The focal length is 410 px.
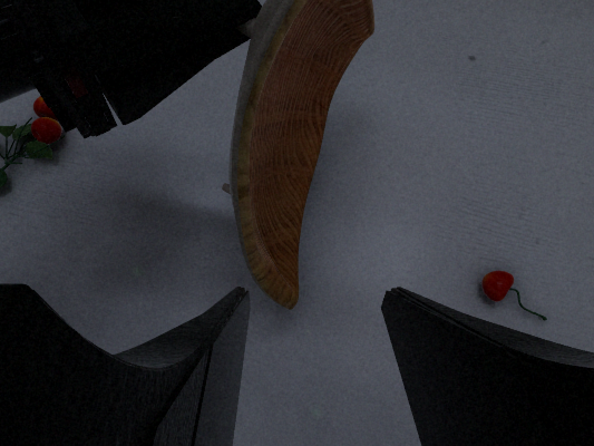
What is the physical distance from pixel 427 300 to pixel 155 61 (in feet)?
0.492

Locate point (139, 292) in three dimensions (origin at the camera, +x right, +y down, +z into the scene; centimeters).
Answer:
(-12.8, 5.7, 32.6)

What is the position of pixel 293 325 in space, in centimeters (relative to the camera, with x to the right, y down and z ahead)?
(-0.3, 8.0, 32.0)

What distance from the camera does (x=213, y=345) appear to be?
75 millimetres

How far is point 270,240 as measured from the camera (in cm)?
28.0

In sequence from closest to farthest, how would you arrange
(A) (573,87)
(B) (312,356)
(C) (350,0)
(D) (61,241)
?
(C) (350,0), (B) (312,356), (D) (61,241), (A) (573,87)

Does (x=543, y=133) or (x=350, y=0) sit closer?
(x=350, y=0)

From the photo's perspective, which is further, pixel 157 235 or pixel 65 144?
pixel 65 144

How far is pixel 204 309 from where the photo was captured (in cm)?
32.2

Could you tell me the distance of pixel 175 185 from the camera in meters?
0.355

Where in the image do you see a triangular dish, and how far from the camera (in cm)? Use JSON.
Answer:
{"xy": [308, 55], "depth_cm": 27.9}

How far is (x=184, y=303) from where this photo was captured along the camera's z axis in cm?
32.4

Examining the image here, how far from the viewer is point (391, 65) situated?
1.296ft

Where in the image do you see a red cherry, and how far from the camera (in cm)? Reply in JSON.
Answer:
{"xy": [502, 281], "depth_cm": 31.2}

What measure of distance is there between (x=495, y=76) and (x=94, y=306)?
0.411m

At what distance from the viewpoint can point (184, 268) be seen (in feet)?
1.091

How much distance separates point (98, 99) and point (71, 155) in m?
0.232

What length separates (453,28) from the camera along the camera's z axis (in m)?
0.409

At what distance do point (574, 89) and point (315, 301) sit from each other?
30.9 cm
